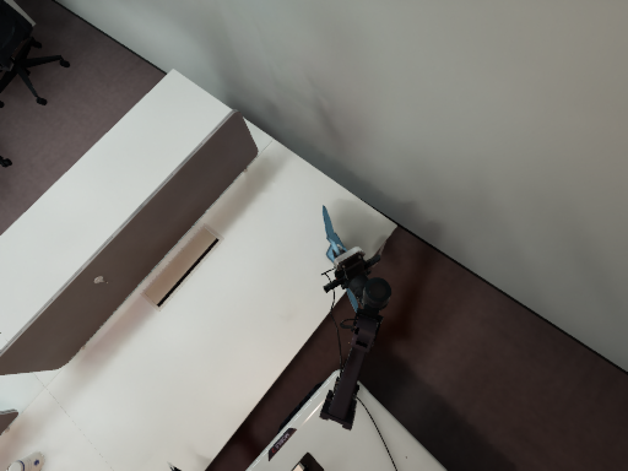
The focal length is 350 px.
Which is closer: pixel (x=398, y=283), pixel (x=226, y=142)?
pixel (x=226, y=142)

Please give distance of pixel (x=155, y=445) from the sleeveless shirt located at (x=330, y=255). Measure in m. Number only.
0.97

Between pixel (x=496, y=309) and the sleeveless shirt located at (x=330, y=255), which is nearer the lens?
sleeveless shirt located at (x=330, y=255)

